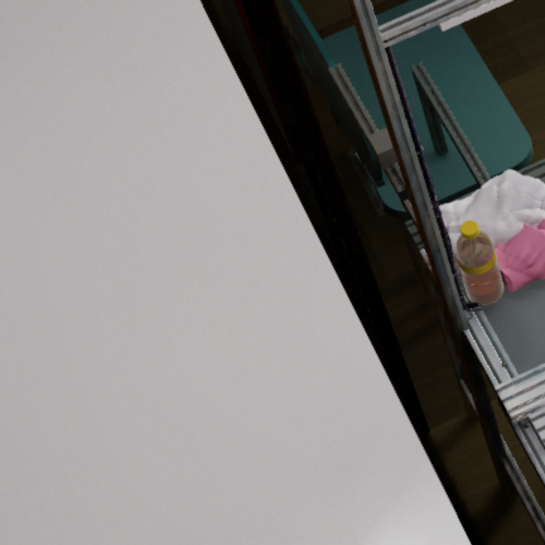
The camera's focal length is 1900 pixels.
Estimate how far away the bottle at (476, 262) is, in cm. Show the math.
True size ≈ 8.5 cm
Edge pixels: (459, 267), (496, 258)
Size in pixels = sqrt((496 - 459)^2 + (267 - 258)^2) = 38 px
Distance from the camera = focal length * true size / size in pixels = 1900 * 8.5 / 38 = 425.0 cm
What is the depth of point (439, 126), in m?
4.882
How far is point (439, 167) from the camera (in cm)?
494.4
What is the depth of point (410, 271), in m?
5.329
